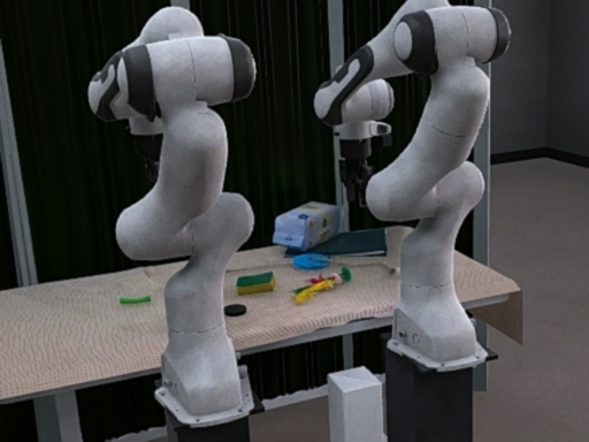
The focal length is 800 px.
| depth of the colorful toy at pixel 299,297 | 2.01 m |
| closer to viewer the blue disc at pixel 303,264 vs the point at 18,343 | The point at 18,343 |
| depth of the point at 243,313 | 1.94 m |
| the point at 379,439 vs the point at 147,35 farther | The point at 379,439 |
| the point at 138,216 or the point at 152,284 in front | The point at 138,216 |
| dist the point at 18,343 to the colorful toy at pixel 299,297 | 0.67 m |
